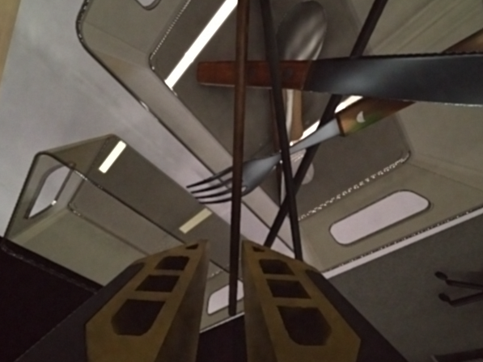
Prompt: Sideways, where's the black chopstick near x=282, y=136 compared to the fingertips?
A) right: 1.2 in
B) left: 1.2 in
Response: A

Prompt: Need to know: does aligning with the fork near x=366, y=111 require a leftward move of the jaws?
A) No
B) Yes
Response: A

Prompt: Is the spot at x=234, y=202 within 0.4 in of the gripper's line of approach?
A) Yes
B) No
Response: B

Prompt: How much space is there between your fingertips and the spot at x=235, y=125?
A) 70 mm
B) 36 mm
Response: A

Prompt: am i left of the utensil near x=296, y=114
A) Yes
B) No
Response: A

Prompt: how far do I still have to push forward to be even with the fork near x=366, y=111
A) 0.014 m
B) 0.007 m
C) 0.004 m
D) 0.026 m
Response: D

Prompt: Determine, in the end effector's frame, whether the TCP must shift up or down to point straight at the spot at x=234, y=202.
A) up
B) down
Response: A

